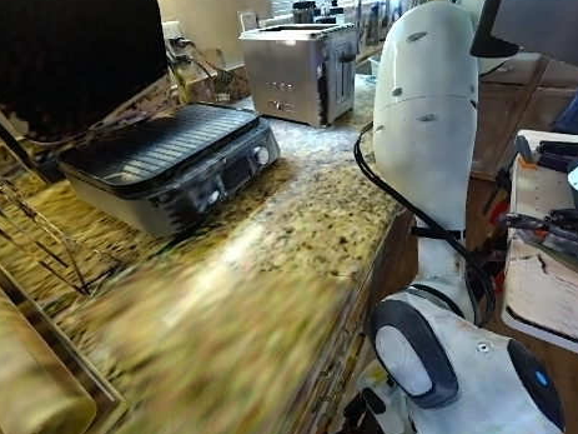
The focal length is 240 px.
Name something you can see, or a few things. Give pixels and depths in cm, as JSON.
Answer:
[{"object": "silver toaster", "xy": [302, 74], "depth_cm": 54.5}, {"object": "wire rack", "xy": [86, 293], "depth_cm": 32.4}]

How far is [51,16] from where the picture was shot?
0.390 metres

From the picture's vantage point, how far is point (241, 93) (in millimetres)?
865

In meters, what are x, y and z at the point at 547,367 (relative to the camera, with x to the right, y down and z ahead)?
(1.062, 0.610, 0.852)

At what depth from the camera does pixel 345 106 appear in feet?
2.070

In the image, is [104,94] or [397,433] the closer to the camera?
[397,433]

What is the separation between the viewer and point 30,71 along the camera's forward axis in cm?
40.9

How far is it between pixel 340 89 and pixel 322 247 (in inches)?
17.57

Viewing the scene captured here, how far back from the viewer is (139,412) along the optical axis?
0.744ft

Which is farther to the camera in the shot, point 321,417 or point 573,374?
point 573,374

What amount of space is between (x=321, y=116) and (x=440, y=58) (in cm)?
38.5

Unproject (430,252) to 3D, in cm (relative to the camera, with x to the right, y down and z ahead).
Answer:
(20.8, 5.0, 32.6)

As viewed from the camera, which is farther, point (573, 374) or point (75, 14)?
point (573, 374)

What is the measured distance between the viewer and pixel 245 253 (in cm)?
34.6

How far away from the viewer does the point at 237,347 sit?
0.828 ft

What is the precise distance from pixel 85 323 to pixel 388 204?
42.2 centimetres

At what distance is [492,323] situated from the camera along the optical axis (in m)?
1.008

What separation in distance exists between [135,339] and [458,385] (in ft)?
1.084
